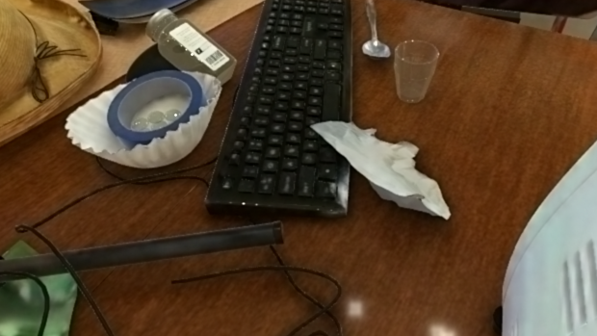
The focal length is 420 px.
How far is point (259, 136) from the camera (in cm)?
45.1
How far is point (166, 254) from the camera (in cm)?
33.1
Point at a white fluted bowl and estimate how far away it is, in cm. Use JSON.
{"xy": [83, 121], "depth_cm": 46.3}
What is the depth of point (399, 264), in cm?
37.3
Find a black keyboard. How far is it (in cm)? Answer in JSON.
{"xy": [276, 165], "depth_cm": 42.6}
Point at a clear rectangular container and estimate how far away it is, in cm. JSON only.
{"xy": [177, 50], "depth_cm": 51.2}
